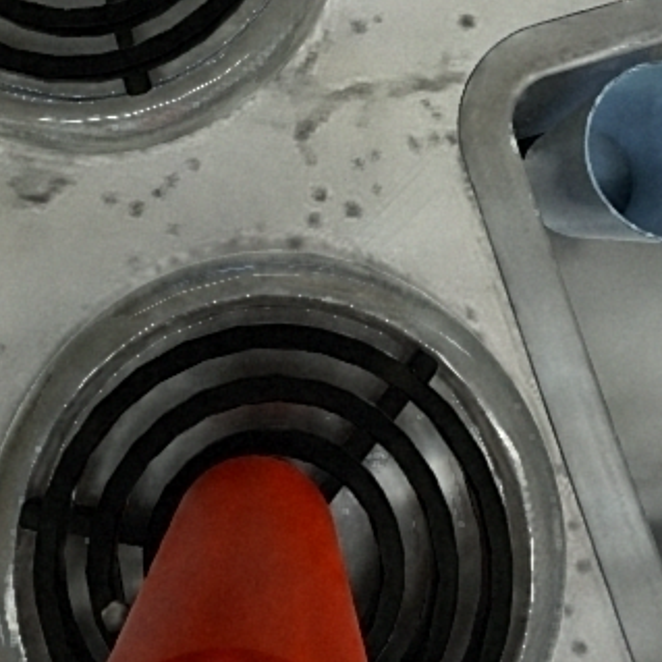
How far is it from the spot at pixel [113, 7] over to the spot at pixel [299, 283], in cm? Round it.
Answer: 8
whether the spot at pixel [113, 7] is farther from the viewer than the spot at pixel [503, 175]
(Y/N)
Answer: N.
Depth reading at the spot at pixel [575, 277], in cm? Round it.
Answer: 25
